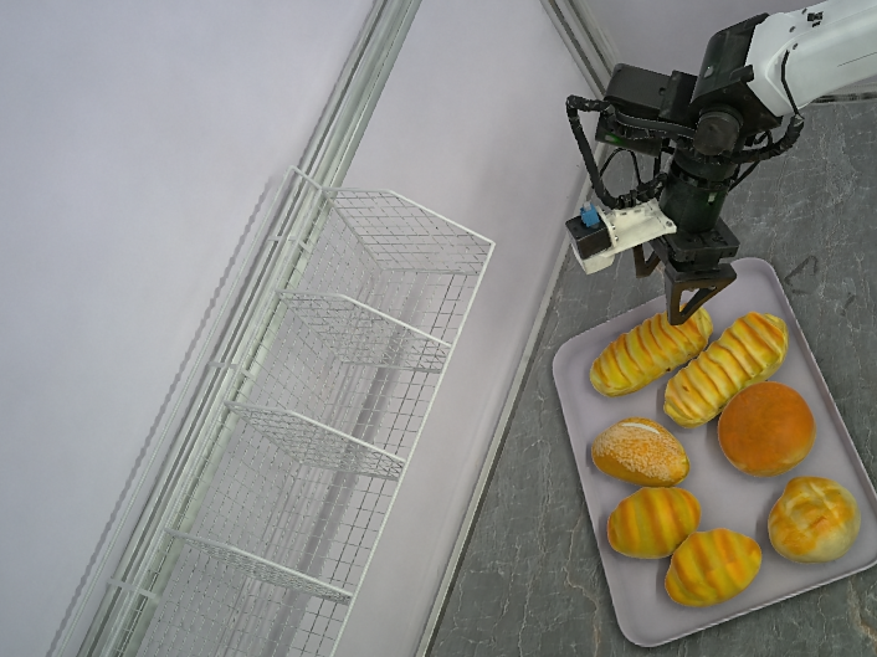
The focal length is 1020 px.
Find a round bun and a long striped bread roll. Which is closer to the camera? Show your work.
Round bun: pixel (762, 420), depth ≈ 97.3 cm
Long striped bread roll: pixel (610, 375), depth ≈ 110.1 cm
Compare the depths: 97.3 < 110.1
Closer: round bun
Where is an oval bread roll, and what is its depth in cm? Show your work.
Position in the image: (640, 451)
Edges: (595, 438), (690, 465)
Size in the image = √((690 − 595)² + (465 − 438)²) = 99 px
Real size ≈ 10.9 cm
Distance = focal length × real size ÷ size in the image = 1020 × 10.9 ÷ 99 = 112.3 cm
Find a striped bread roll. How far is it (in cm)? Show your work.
Position in the image: (670, 523)
Edges: (607, 522), (700, 522)
Size in the image = 700 − 607 = 93 px
Real size ≈ 9.1 cm
Distance = focal length × real size ÷ size in the image = 1020 × 9.1 ÷ 93 = 99.8 cm
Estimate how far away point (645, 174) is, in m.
1.263
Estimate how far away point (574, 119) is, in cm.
88.0
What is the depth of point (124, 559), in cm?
79.2
